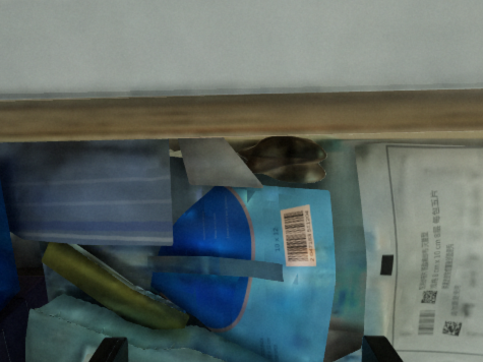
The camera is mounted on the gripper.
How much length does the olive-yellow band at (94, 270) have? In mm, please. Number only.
91
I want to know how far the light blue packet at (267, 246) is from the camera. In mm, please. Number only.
128
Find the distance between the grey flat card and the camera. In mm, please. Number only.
123
